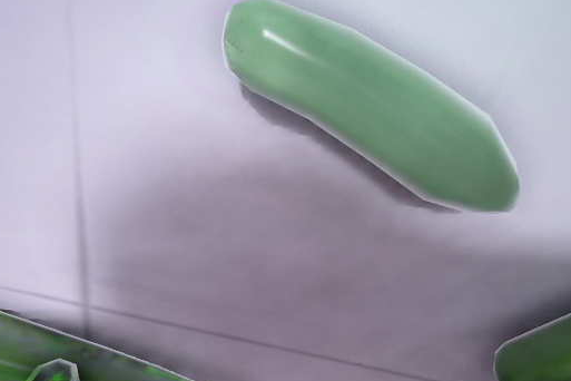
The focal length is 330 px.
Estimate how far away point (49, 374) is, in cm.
7.9
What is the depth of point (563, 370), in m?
0.078
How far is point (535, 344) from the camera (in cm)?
8.4
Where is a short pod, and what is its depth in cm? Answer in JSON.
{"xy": [430, 162], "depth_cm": 4.6}
